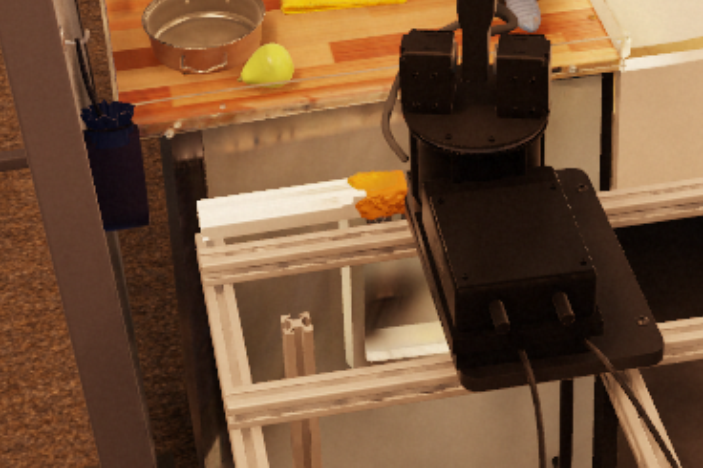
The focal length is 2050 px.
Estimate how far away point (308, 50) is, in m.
1.643
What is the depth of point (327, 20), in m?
1.680
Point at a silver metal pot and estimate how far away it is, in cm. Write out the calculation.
Location: (226, 39)
Endpoints: (151, 46), (263, 2)
Size in pixels = √((263 − 151)² + (46 − 2)²) = 120 px
Actual size ≈ 9.8 cm
Depth = focal length × actual size ÷ size in pixels = 2050 × 9.8 ÷ 120 = 167.4 cm
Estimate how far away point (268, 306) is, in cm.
170.3
